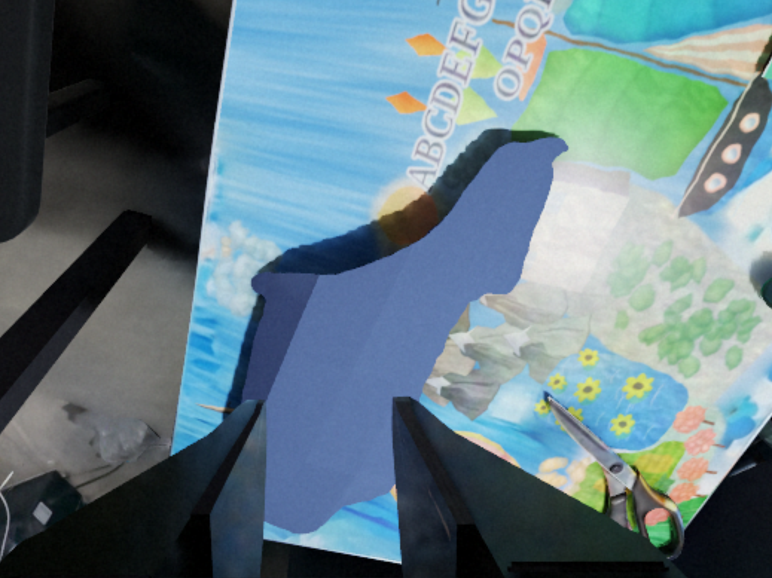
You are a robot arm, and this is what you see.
> fingertips to the black handled scissors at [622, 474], full move in tool frame pls
Right 8.2 inches, down 4.7 inches and forward 10.0 inches
> fingertips to the blue-grey cloth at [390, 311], full move in tool frame pls
Right 1.4 inches, up 0.3 inches and forward 7.5 inches
> fingertips to point [545, 107], full move in tool frame pls
Right 4.5 inches, up 4.6 inches and forward 6.9 inches
> fingertips to point [206, 250], full move in tool frame pls
Left 2.9 inches, up 1.6 inches and forward 8.3 inches
